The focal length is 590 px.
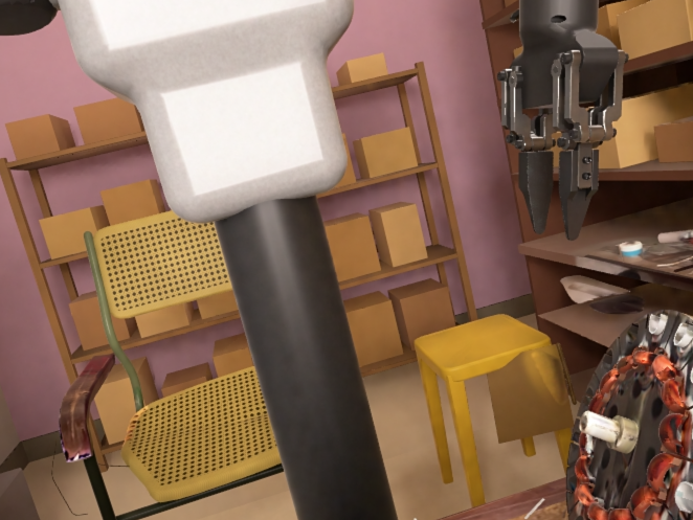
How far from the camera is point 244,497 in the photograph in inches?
77.97

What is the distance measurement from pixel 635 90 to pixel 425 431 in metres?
1.395

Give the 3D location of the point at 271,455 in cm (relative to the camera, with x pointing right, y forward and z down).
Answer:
(-14.6, 115.2, 38.0)

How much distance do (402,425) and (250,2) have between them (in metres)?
1.864

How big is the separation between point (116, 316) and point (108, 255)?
14.7 cm

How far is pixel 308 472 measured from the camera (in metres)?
0.725

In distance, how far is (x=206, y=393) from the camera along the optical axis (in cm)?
140.4

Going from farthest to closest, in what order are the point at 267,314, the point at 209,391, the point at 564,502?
the point at 209,391 → the point at 267,314 → the point at 564,502

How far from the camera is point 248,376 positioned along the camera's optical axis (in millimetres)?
1434

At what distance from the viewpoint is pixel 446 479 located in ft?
5.830

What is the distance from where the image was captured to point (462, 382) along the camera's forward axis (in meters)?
1.459

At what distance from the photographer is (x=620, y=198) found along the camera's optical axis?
2091mm

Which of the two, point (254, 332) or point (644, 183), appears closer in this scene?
point (254, 332)

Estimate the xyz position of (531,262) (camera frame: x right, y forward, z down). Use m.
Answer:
(0.645, 2.077, 0.007)

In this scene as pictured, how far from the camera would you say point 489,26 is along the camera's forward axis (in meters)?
1.904

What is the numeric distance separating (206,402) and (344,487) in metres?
0.730

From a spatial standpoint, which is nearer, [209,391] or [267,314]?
[267,314]

